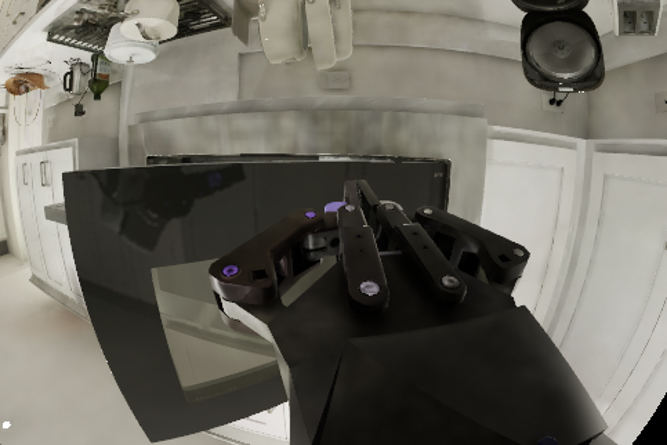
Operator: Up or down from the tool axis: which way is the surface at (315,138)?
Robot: down
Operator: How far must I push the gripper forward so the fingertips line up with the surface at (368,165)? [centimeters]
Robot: roughly 14.6cm
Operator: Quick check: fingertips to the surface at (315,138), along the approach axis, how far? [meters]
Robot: roughly 0.304m
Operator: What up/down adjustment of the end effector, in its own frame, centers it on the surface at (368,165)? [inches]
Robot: down: 1.2in
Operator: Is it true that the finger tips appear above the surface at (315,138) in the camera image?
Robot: no
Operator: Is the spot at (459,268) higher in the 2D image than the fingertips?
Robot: no
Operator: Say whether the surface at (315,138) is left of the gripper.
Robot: yes
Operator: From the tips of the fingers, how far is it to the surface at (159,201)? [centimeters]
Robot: roughly 14.8cm
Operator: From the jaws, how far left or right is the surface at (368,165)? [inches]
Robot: right: 1.7in
